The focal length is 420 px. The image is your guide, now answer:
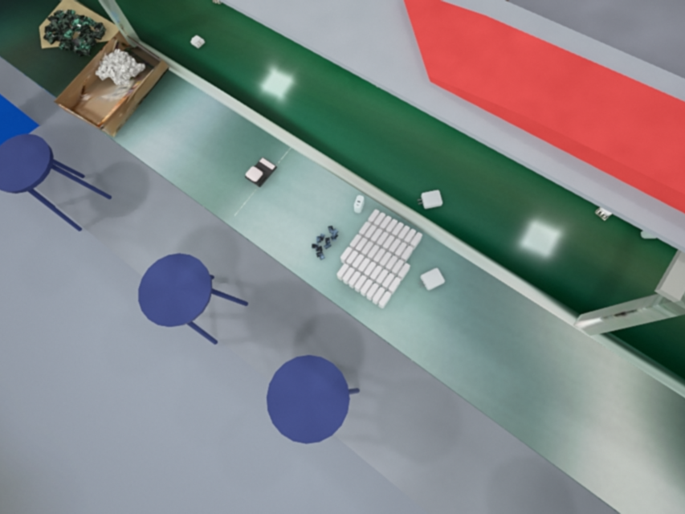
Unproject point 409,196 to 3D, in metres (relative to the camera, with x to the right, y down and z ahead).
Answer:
(0.228, -0.206, 1.424)

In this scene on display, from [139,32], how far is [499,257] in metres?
1.70

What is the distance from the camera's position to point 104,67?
1612 mm

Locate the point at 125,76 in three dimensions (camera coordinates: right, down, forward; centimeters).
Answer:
(-84.7, -70.4, 160.3)

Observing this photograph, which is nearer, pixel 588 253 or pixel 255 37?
pixel 588 253

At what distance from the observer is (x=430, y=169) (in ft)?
4.75

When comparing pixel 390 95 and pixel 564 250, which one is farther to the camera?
pixel 390 95

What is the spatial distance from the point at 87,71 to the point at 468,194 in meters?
1.54

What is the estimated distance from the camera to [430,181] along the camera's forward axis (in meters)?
1.44

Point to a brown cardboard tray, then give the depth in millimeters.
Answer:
(99, 97), 1639 millimeters

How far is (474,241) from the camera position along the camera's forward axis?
4.467 ft

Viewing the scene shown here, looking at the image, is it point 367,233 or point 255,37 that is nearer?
point 367,233

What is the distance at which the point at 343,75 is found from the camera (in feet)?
5.23

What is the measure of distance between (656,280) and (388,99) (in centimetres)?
105.4

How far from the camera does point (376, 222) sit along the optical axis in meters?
1.35

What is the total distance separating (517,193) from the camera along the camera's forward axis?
1.40 metres

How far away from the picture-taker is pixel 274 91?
1594 mm

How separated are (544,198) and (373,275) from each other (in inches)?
24.80
